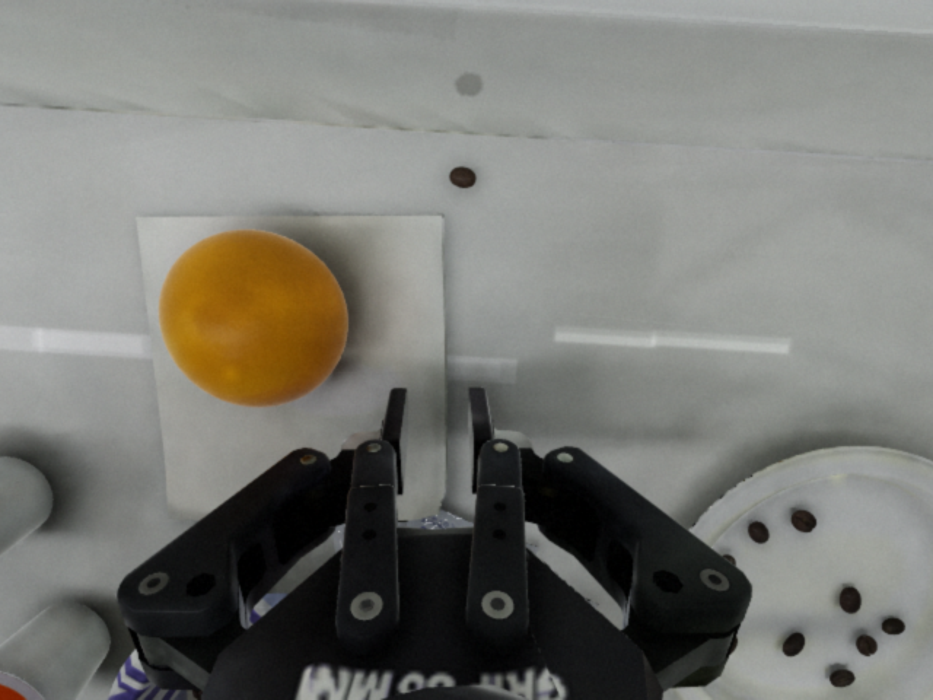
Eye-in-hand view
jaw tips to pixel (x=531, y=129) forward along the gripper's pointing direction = 3.3 centimeters.
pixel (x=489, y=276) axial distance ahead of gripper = 3.2 centimeters.
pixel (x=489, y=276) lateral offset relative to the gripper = Right by 2.1 centimeters.
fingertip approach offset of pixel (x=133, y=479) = 1.3 centimeters.
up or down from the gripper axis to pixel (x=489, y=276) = Up.
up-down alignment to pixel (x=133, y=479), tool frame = Down by 4.5 centimeters.
